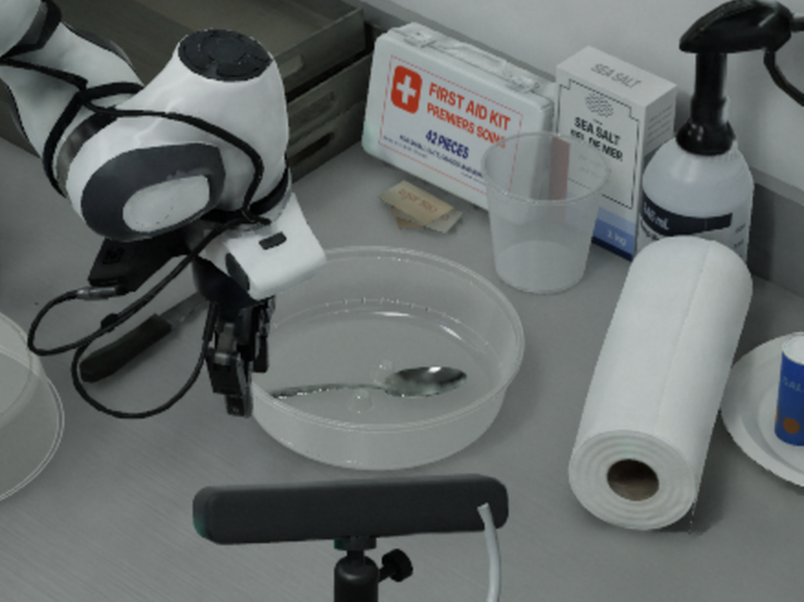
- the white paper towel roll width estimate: 0.10 m
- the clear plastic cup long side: 0.15 m
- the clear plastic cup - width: 0.10 m
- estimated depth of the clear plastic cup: 2.75 m
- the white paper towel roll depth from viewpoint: 2.57 m
